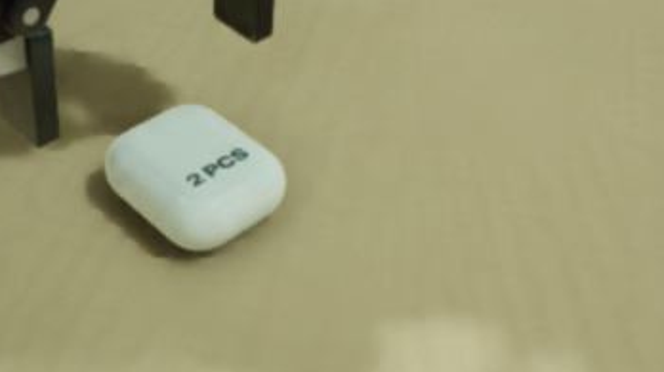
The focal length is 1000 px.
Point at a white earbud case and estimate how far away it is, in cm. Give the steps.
Position in the image: (157, 168)
Edges: (139, 124), (253, 224)
Apparent span = sqrt((253 - 139)^2 + (224 - 124)^2) = 152 px
Actual span ≈ 5.1 cm
Depth = focal length * actual span / apparent span = 1000 * 5.1 / 152 = 33.6 cm
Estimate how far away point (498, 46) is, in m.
0.404
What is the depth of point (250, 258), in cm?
30.7
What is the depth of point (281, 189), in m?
0.314
